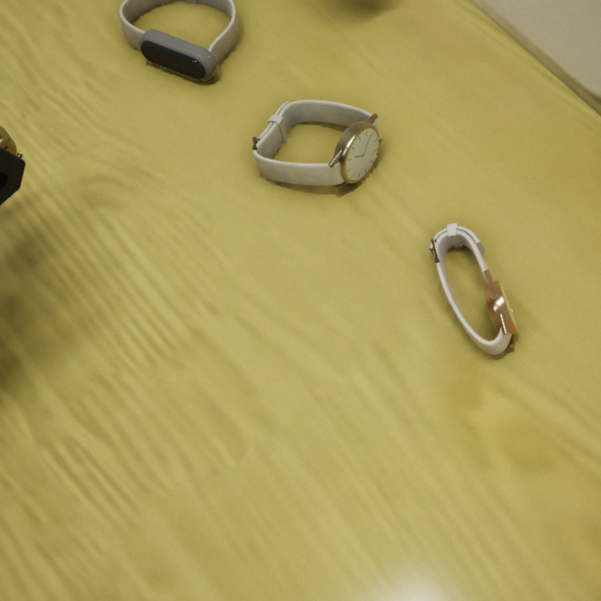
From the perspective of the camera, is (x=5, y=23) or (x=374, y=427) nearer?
(x=374, y=427)

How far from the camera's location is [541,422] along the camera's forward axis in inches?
18.17

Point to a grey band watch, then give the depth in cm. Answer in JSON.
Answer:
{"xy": [161, 54], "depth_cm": 57.2}

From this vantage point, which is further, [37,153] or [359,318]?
[37,153]

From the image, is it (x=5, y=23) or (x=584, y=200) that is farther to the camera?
(x=5, y=23)

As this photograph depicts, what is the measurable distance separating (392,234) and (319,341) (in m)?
0.073

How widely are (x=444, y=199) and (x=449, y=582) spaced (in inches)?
7.99

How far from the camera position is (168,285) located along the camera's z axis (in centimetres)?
50.8

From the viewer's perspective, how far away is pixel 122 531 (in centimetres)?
44.2

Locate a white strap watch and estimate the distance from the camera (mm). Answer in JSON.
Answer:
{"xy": [350, 146], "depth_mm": 512}

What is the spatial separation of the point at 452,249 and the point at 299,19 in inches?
7.35

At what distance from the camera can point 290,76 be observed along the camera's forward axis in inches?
22.78

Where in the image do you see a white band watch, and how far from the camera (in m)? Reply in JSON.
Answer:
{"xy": [491, 289], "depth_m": 0.470}

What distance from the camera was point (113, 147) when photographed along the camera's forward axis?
21.87 inches

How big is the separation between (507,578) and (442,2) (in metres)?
0.350

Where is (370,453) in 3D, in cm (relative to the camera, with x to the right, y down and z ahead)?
(3.2, 7.0, 45.7)

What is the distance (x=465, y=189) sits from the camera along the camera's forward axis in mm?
532

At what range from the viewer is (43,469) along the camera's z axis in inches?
18.04

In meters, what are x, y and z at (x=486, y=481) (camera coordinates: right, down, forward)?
(0.084, 0.081, 0.448)

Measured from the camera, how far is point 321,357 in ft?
1.585
